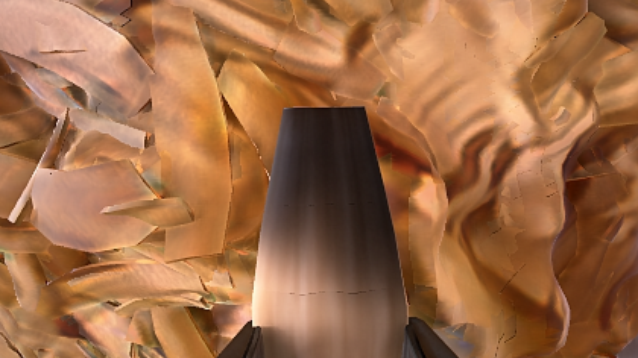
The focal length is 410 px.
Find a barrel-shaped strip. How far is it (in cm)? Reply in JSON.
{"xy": [334, 276], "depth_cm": 8.2}
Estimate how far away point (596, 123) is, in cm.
12.5
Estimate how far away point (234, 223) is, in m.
0.096
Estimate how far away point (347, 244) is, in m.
0.080
